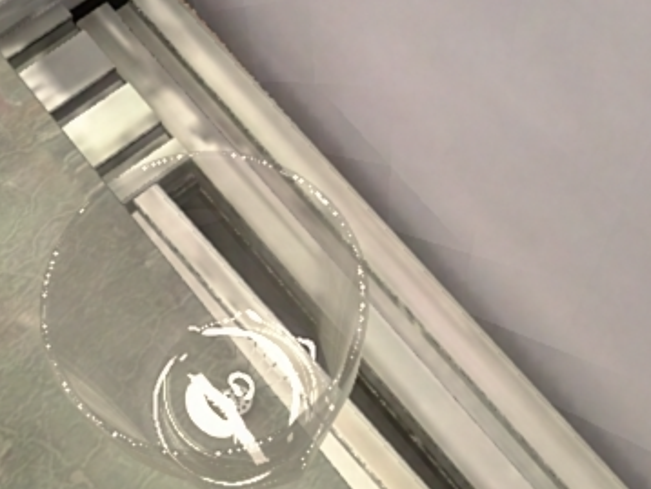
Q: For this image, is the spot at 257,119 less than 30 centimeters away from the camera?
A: no
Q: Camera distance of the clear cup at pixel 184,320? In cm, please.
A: Looks like 39.6 centimeters.
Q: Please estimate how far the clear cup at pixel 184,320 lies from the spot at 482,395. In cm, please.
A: Best guess: 10.9 centimeters.
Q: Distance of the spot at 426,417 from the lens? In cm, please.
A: The spot at 426,417 sits about 43.1 centimeters away.
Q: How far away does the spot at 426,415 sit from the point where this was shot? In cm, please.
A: I'd estimate 43.1 centimeters.
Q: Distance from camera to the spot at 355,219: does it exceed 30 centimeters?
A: yes
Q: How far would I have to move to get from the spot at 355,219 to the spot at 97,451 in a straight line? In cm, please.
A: Approximately 13.0 centimeters.
